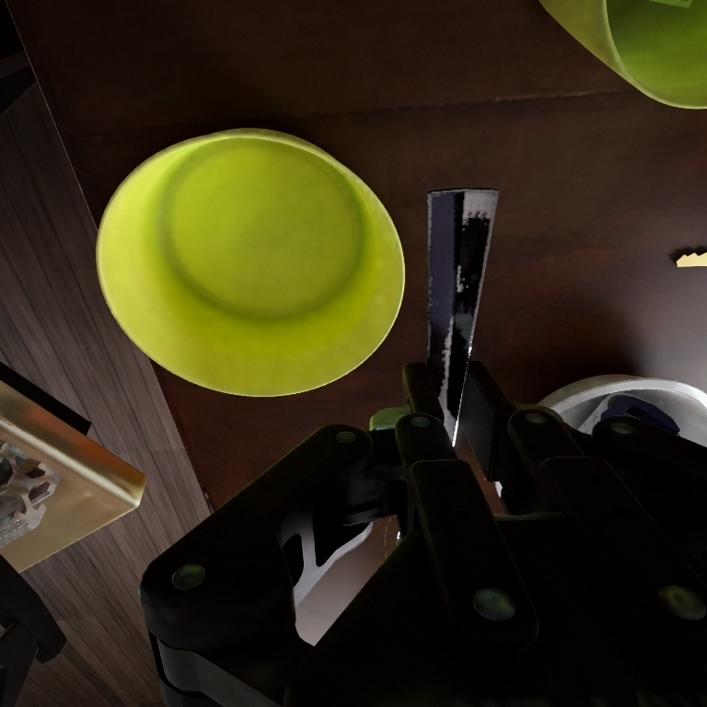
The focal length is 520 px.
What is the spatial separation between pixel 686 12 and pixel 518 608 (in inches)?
7.99

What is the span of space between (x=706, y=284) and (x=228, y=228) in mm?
254

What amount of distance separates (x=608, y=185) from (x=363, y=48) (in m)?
0.129

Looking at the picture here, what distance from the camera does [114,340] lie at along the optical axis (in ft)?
3.901

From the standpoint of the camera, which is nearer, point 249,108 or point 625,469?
point 625,469

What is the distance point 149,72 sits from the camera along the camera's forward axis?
20.1 centimetres

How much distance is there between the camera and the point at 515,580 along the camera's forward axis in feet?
0.244

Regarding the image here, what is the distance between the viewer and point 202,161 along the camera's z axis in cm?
22.0

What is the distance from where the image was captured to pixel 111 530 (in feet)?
5.389

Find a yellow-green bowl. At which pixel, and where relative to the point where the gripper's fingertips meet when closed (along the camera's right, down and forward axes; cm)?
[232,258], offset (-8.7, -5.7, 7.8)

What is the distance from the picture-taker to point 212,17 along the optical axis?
0.191 meters

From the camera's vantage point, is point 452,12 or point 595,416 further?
point 595,416

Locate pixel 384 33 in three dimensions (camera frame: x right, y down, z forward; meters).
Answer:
(0.012, -0.122, 0.198)

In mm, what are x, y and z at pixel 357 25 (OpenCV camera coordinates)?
(2, -123, 196)

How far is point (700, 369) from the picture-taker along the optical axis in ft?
1.064

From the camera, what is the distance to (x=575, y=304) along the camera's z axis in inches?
11.24

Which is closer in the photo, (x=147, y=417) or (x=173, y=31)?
(x=173, y=31)

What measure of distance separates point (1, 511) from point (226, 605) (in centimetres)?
29.0
